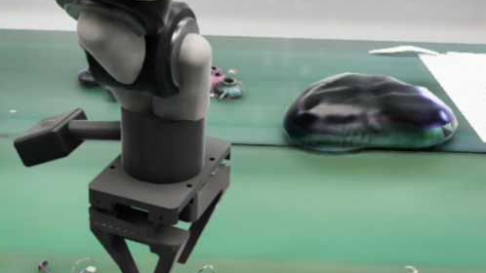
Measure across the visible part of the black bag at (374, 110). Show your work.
Real size: about 20.9 cm
Endpoints: (284, 114), (448, 107)
Apparent size = sqrt((448 - 284)^2 + (114 - 107)^2) = 164 px
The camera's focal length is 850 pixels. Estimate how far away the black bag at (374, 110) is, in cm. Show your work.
Distance from the camera = focal length * real size / apparent size = 850 * 20.9 / 164 = 108.3 cm
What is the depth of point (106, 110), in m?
1.119
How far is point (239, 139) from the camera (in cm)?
106.0
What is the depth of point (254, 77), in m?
1.222
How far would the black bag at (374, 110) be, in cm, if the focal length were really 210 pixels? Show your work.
Distance from the camera = focal length * real size / apparent size = 210 * 20.9 / 164 = 26.8 cm
